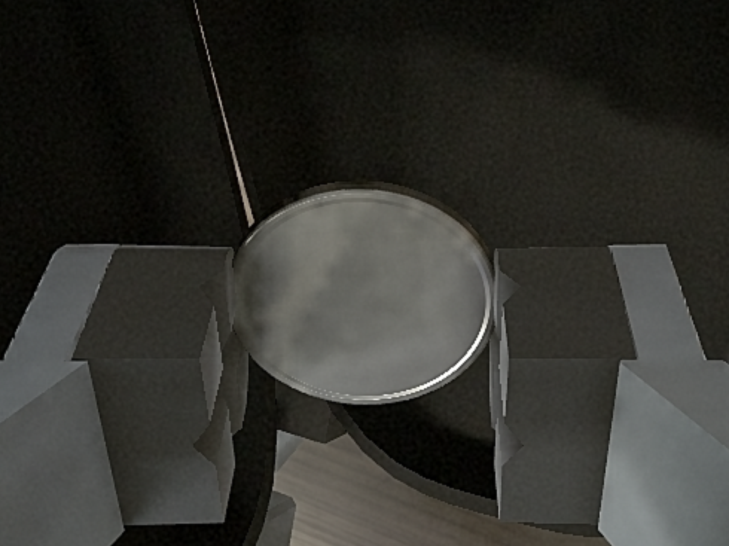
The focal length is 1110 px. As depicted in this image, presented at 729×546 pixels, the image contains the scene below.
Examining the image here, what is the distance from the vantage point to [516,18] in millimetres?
115

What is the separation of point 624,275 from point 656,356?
0.010m

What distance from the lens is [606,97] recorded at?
11.6 centimetres

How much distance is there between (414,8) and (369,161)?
0.022 metres

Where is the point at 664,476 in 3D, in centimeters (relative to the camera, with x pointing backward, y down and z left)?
(-7.9, 1.5, -2.2)

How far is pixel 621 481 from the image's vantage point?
8.5 centimetres

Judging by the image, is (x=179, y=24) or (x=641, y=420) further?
(x=179, y=24)

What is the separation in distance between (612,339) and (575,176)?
4.6 cm

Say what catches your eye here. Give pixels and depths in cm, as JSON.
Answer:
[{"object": "silver-grey disc", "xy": [400, 265], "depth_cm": 9.5}]

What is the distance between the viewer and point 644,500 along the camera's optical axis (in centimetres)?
8.2

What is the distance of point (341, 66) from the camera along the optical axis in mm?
126

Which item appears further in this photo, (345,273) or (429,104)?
(429,104)

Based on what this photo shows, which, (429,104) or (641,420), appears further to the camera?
(429,104)

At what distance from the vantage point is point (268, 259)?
0.095 meters

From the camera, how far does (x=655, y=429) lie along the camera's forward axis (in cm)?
7.8

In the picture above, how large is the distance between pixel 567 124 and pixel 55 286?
0.059 meters

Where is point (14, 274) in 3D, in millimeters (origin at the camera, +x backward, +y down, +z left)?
(-119, 0, 37)

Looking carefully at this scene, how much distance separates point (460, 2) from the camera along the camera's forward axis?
0.380 feet
